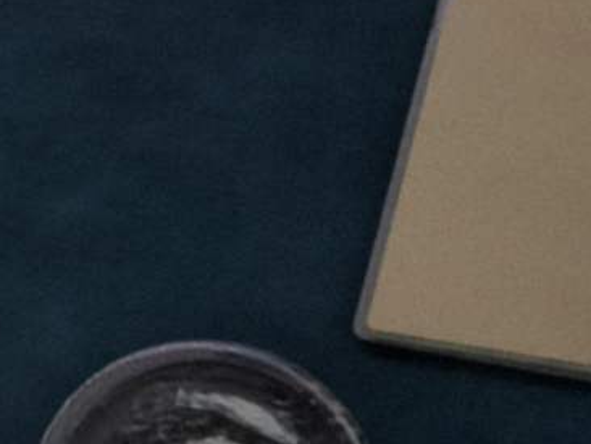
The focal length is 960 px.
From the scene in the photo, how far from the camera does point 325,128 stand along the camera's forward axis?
0.855 feet

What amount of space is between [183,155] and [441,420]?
93mm

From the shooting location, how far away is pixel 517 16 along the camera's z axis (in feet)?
0.930

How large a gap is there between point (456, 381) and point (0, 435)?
102 mm

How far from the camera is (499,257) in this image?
9.17 inches

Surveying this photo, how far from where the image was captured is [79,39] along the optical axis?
269 mm

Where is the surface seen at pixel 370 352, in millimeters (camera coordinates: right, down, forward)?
(17, 30, 222)

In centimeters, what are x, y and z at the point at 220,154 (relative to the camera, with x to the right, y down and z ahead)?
(-2.0, -1.8, 25.1)

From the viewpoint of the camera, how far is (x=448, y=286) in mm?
226

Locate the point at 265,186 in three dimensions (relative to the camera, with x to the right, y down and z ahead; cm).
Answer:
(-0.8, -0.9, 24.7)

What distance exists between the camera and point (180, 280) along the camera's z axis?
8.92 inches

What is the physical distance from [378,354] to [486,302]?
0.027 metres

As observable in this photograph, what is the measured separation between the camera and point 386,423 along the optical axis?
8.34 inches

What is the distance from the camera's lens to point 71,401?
157 millimetres

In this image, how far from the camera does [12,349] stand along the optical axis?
0.210 meters
